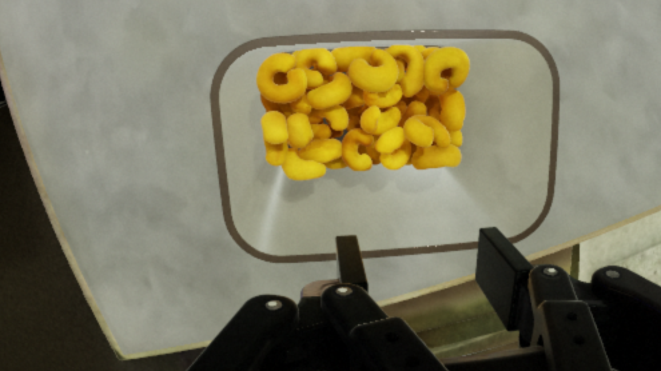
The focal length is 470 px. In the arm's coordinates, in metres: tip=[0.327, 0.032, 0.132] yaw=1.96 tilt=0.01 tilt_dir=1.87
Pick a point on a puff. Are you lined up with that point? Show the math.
Puff: pixel (373, 124)
Going straight down, the gripper lands at: (367, 150)
Error right in the image ≈ 0.001 m
Error up in the image ≈ 0.022 m
Image right, in the arm's axes = (cos(yaw), sin(yaw)) = (cos(1.96), sin(1.96)) = (-0.379, 0.925)
Image up, in the arm's axes = (-sin(yaw), cos(yaw)) = (-0.925, -0.379)
Move = error right × image right + error up × image up = 0.001 × (-0.379, 0.925) + 0.022 × (-0.925, -0.379) = (-0.021, -0.007) m
New position = tip + move = (0.327, 0.032) + (-0.021, -0.007) = (0.306, 0.025) m
Length of the move = √((-0.021)² + (-0.007)²) = 0.022 m
Lined up (within 0.02 m)? 0.022 ≥ 0.02, so no
